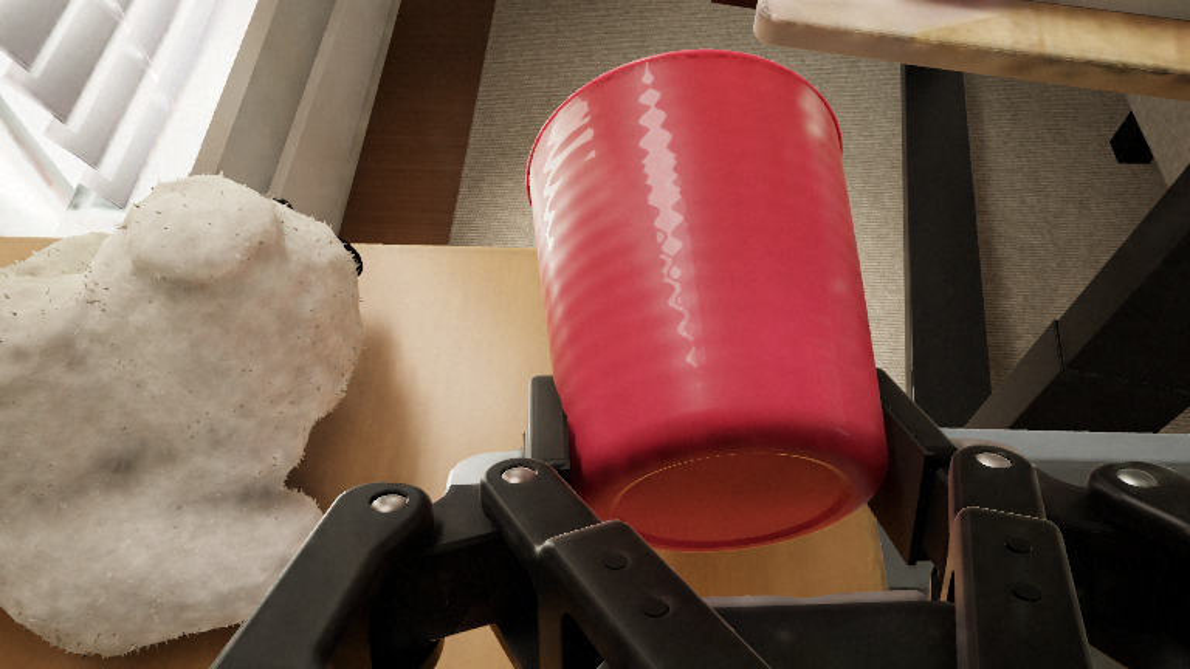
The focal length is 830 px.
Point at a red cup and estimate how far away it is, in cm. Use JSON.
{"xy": [770, 335], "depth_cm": 13.2}
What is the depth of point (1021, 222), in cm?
128.0
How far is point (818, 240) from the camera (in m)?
0.147
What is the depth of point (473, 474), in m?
0.133
